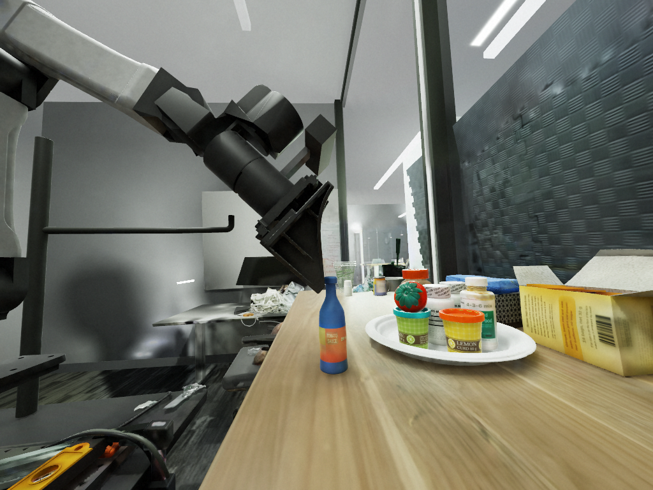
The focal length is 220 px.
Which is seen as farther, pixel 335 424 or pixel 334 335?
pixel 334 335

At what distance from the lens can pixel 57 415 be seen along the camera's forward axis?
451 mm

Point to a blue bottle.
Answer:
[327, 316]

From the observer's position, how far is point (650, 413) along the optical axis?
0.175 meters

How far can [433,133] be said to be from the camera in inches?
29.25

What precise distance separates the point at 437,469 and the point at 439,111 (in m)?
0.904

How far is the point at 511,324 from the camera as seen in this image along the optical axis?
38.5 centimetres

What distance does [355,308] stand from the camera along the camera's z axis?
0.594 meters

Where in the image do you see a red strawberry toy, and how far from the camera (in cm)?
(404, 293), 30.3 cm

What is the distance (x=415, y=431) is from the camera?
0.542ft

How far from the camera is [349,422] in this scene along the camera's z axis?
17.7cm

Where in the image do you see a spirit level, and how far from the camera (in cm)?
(58, 471), 27.3 cm

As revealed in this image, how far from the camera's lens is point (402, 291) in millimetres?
306

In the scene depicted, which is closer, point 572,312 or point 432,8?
point 572,312

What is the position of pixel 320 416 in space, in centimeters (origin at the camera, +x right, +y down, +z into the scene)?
(-0.5, 14.2, 18.5)

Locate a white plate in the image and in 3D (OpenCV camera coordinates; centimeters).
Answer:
[510, 345], at (23.5, 12.8, 28.4)

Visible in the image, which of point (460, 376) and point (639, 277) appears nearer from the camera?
point (460, 376)

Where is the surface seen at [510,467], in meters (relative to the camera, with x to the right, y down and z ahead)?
(0.111, 0.134, 0.135)

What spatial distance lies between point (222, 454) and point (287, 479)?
2.02 inches

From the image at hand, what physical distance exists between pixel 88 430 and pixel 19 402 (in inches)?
11.66

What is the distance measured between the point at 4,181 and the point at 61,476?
14.12 inches
